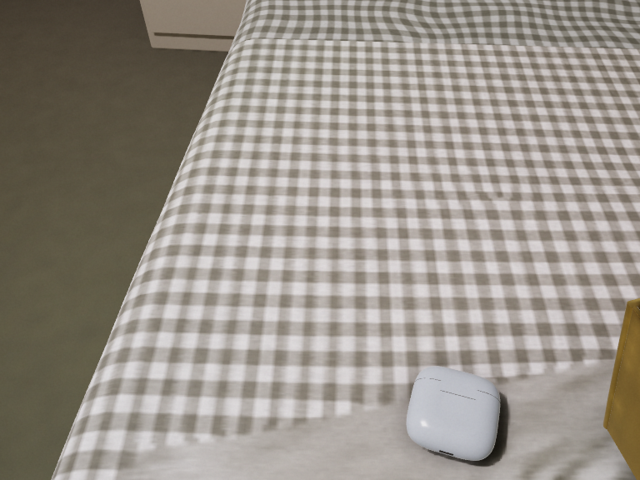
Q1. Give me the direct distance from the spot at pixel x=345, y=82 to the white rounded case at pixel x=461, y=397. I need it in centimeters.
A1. 34.7

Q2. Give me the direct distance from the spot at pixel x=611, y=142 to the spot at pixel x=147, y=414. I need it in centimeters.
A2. 43.9

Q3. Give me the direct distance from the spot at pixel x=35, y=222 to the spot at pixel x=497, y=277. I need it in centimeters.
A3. 125.6

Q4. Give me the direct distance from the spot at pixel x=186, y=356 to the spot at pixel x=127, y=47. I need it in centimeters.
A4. 173.2

